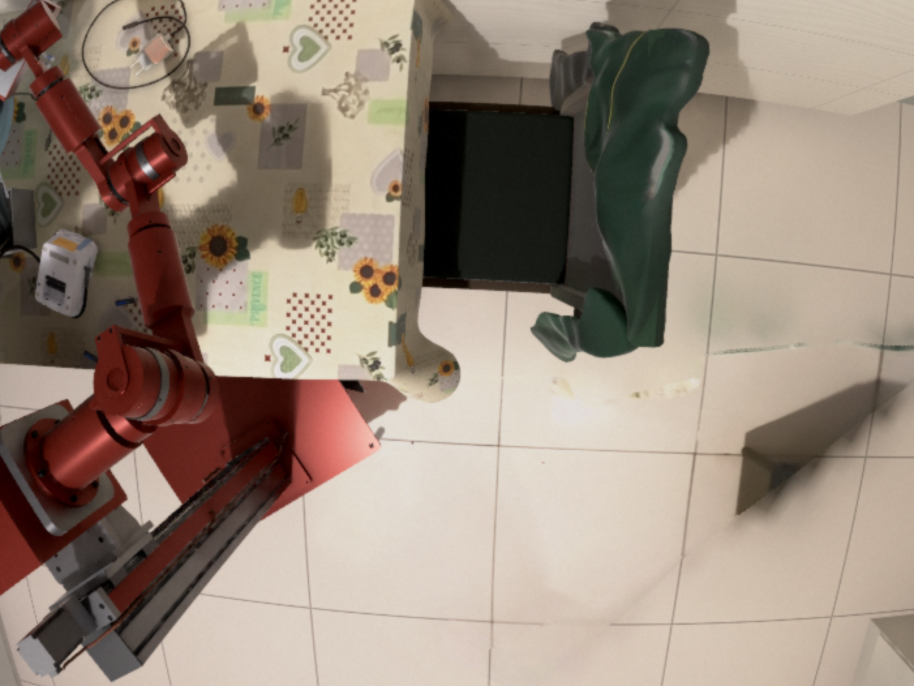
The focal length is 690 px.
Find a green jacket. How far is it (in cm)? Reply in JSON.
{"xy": [640, 192], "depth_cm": 85.0}
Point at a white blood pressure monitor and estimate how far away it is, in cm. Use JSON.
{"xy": [64, 251], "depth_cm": 94.1}
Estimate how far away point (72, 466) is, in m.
0.652
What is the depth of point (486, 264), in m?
1.369
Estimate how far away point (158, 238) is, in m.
0.746
